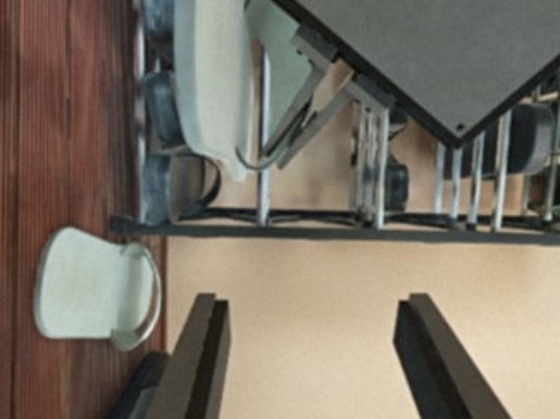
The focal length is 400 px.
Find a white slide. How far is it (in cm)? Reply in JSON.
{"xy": [85, 295], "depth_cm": 40.8}
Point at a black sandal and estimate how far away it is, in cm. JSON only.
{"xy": [394, 187], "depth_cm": 46.1}
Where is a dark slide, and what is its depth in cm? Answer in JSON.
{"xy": [168, 177], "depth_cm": 44.9}
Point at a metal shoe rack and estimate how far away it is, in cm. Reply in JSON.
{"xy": [365, 221], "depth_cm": 53.6}
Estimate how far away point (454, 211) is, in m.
0.60
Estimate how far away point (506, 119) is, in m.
0.46
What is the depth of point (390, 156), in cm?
58.6
